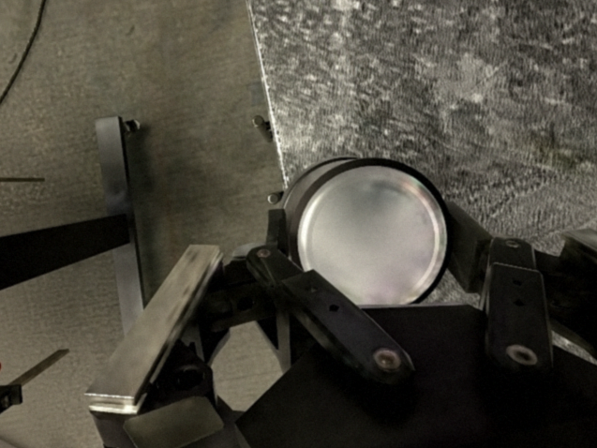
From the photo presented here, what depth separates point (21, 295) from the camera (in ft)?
3.744

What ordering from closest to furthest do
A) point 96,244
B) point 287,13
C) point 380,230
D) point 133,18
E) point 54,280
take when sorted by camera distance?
point 380,230
point 287,13
point 96,244
point 133,18
point 54,280

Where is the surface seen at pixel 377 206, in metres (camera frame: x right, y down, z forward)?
(0.029, -0.006, 0.142)

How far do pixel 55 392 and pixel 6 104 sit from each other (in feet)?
2.926

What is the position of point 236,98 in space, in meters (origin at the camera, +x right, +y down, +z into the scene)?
(-0.178, -0.357, 1.082)

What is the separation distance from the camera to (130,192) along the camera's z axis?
103.5 cm

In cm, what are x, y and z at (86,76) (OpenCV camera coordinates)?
(-61.1, -42.5, 107.0)

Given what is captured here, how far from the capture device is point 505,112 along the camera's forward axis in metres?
0.248

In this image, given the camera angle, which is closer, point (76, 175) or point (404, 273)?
point (404, 273)

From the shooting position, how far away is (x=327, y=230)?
0.466ft

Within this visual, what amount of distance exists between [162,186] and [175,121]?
19.1 cm

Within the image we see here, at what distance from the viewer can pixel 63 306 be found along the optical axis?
1.146m

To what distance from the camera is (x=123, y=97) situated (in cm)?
107.7

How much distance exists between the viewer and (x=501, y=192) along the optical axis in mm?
254

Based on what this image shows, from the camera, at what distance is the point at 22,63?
3.470ft

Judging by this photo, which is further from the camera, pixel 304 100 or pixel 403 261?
pixel 304 100

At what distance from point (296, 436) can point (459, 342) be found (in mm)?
43

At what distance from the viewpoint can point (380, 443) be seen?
0.065 m

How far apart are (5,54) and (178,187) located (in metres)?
0.626

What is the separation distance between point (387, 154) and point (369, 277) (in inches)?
5.06

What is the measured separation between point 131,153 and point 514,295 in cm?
116.1

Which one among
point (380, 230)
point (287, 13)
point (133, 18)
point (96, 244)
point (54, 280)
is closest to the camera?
point (380, 230)

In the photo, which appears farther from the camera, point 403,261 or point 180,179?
point 180,179
